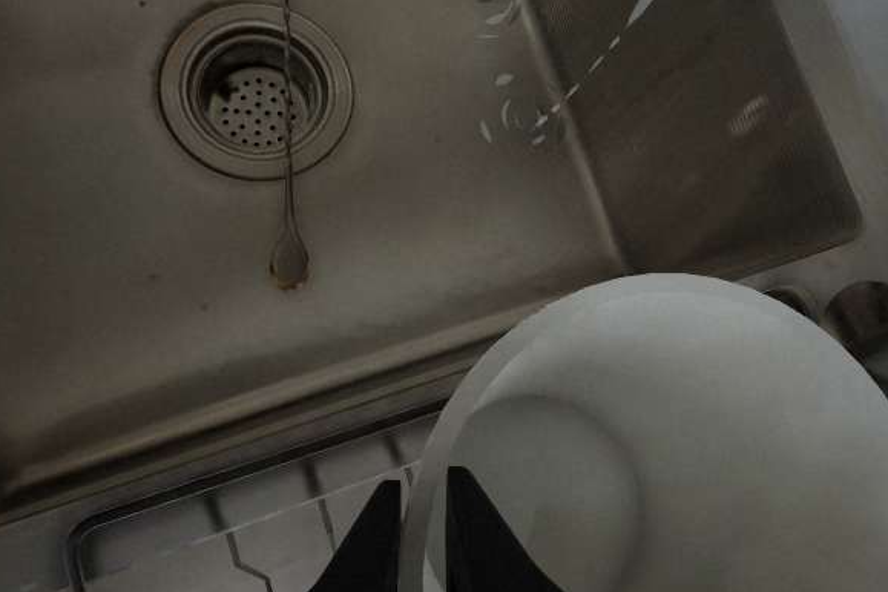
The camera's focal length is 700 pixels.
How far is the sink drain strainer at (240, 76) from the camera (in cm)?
41.6
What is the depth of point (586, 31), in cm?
41.5
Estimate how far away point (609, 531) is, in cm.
17.6
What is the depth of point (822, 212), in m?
0.286
